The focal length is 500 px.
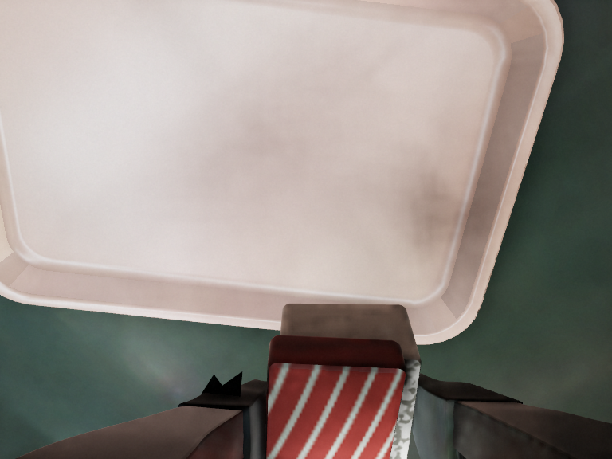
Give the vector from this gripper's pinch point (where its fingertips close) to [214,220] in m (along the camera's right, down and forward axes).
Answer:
(-0.047, -0.042, 0.089)

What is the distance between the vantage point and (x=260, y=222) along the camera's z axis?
21.3 cm

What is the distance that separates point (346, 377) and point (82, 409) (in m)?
0.228

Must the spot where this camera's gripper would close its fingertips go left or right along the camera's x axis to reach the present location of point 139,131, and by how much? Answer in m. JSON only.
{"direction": "left", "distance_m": 0.074}

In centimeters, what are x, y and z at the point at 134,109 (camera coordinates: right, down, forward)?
(-6.6, -4.6, 19.3)

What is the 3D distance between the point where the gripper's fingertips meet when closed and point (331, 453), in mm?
24

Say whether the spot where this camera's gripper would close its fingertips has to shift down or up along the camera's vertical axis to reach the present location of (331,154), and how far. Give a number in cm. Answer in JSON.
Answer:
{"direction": "up", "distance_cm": 6.8}

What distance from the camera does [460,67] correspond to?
18.3 cm

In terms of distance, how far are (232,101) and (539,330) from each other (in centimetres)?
17.5

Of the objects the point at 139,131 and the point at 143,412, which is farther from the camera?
the point at 143,412

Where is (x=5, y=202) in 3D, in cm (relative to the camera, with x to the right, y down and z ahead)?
(-12.7, -1.1, 21.2)

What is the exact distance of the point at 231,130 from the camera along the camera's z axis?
0.642 ft

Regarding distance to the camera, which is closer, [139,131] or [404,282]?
[139,131]

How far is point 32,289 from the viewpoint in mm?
221

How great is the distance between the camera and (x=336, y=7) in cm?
17.5

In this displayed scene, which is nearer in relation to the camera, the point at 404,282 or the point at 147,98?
the point at 147,98

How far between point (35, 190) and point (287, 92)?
0.373 feet

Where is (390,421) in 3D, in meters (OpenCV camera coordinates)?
(0.017, 0.038, 0.098)

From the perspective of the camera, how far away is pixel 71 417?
0.271 m

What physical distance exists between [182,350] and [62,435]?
0.096 meters

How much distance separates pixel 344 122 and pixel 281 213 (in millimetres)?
46

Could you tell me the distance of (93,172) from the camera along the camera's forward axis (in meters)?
0.205

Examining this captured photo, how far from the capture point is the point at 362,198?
0.207 meters

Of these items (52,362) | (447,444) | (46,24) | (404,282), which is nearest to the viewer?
(447,444)

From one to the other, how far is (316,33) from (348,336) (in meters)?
0.116

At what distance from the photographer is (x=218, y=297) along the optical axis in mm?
226

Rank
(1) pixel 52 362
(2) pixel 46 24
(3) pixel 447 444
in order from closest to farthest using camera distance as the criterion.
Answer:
1. (3) pixel 447 444
2. (2) pixel 46 24
3. (1) pixel 52 362
